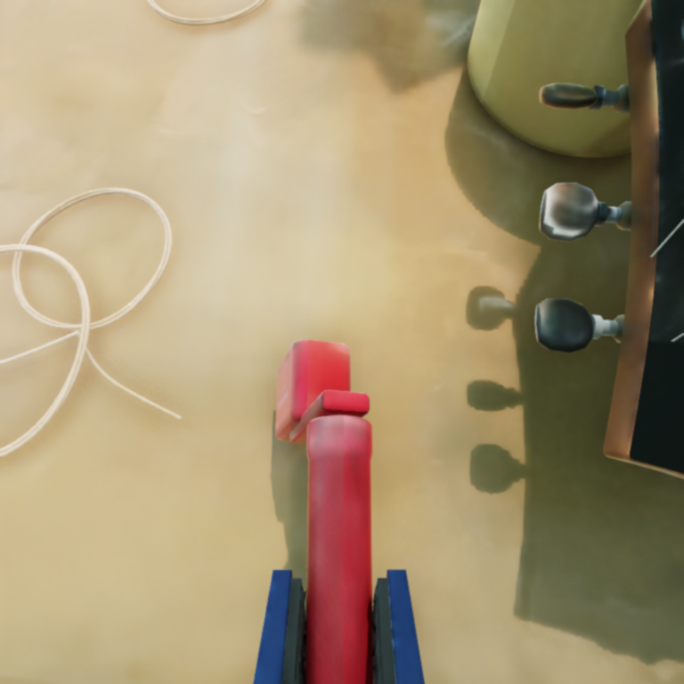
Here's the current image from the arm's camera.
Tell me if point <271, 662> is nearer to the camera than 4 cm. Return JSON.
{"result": false}
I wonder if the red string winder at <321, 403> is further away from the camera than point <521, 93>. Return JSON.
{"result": false}
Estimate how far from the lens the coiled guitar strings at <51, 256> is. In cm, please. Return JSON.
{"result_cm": 19.6}
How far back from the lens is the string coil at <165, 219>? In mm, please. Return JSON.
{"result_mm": 205}
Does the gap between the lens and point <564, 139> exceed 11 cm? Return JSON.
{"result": true}
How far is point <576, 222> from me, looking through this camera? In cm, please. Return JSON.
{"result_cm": 13.8}
